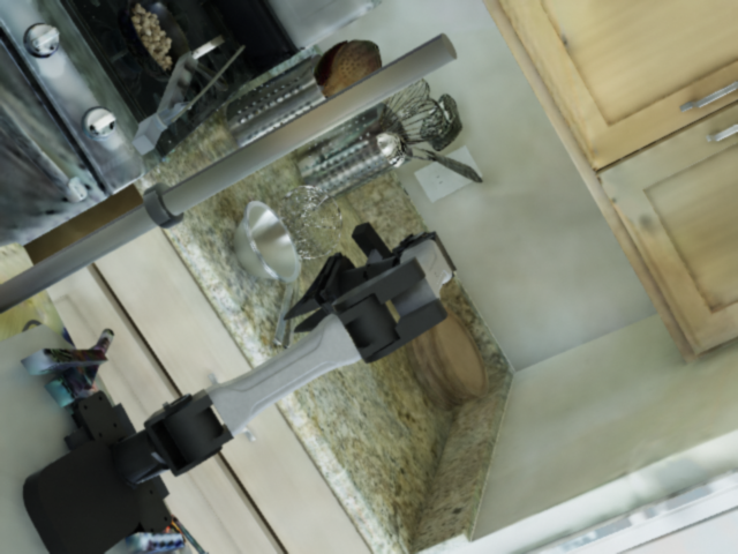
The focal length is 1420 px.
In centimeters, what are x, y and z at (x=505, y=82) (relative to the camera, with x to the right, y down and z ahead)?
(25.1, -35.7, 261.0)

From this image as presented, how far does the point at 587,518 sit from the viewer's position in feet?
7.224

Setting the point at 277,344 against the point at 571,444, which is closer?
the point at 277,344

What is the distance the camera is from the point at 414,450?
8.172 feet

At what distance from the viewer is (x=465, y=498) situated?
7.770 feet

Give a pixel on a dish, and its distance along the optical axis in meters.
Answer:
(245, 244), 2.192 meters

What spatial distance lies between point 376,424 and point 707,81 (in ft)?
2.552

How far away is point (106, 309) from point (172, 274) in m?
0.133

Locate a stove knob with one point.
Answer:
[100, 129]

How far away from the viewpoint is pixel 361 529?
7.375 ft

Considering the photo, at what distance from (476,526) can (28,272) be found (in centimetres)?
92.1

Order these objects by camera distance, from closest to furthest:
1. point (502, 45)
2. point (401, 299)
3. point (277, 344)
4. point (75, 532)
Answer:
point (75, 532) → point (401, 299) → point (277, 344) → point (502, 45)

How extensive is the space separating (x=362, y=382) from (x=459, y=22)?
2.246 feet

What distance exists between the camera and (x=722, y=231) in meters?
2.300

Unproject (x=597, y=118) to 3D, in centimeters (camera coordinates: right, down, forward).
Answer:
(36.5, -25.3, 226.7)

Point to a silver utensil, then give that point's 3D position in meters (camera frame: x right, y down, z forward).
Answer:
(287,297), at (-0.131, 0.032, 2.283)

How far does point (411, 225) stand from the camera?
2729 mm

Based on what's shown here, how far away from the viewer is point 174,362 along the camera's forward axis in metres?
2.221

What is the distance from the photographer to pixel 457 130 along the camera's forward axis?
8.469 feet

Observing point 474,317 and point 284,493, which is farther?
point 474,317
